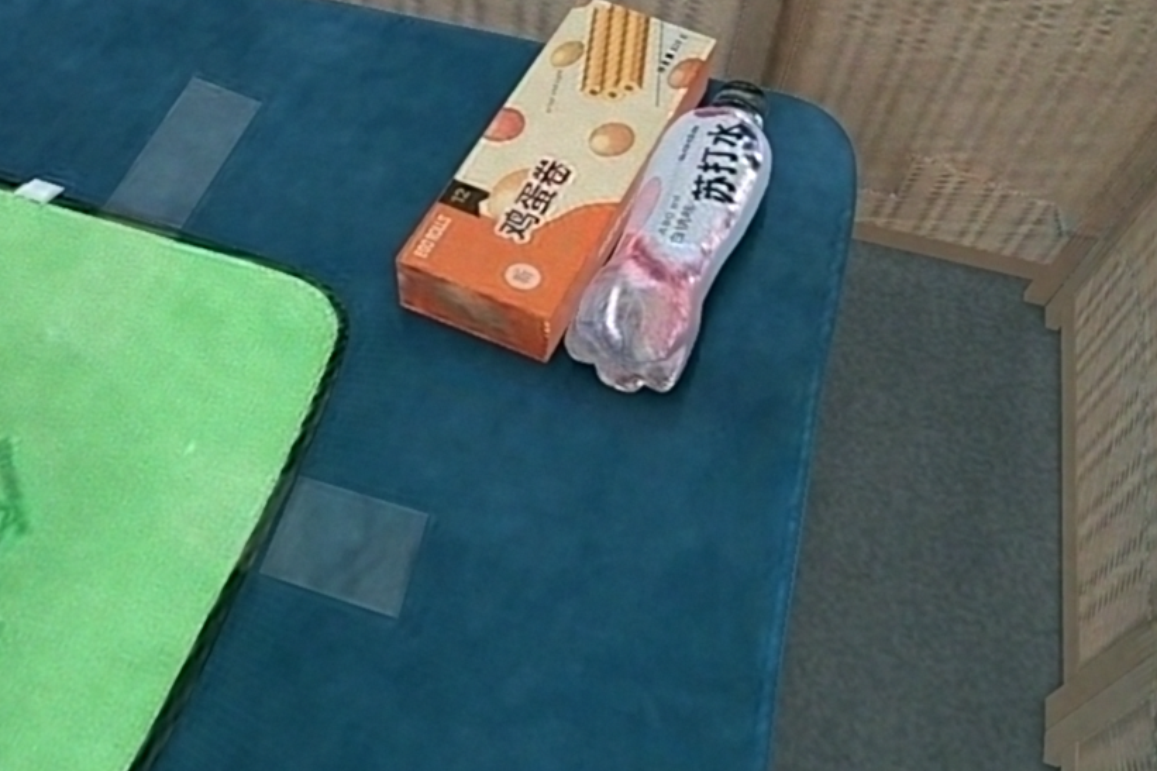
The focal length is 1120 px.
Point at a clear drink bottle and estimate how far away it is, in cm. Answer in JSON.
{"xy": [692, 157], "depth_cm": 58.4}
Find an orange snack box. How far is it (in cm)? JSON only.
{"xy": [571, 128], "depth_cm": 62.2}
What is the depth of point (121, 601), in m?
0.512
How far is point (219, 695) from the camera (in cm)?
48.9
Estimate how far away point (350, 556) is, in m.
0.525
